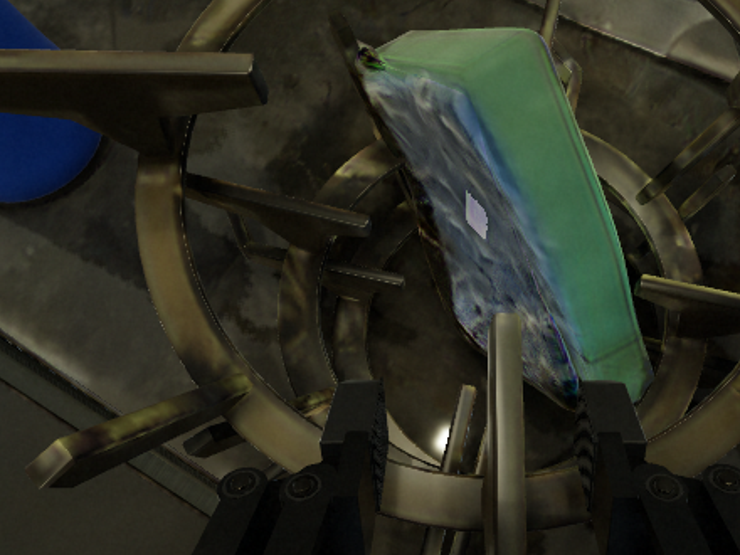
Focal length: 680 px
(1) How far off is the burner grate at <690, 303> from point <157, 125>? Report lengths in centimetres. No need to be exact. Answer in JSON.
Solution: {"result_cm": 14}
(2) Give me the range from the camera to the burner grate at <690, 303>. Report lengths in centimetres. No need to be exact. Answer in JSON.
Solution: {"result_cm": 17}
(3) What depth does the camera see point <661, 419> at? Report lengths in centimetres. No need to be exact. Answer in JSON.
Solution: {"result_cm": 19}
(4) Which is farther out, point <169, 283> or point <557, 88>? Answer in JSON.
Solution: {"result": "point <169, 283>"}
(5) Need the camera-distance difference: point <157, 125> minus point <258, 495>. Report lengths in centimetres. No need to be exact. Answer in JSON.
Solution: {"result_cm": 6}
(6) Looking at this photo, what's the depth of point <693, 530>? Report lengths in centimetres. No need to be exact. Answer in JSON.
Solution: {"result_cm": 9}
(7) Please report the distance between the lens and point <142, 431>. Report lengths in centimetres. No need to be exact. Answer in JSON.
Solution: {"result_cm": 14}
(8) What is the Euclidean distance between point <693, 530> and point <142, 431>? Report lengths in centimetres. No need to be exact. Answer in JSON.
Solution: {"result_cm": 10}
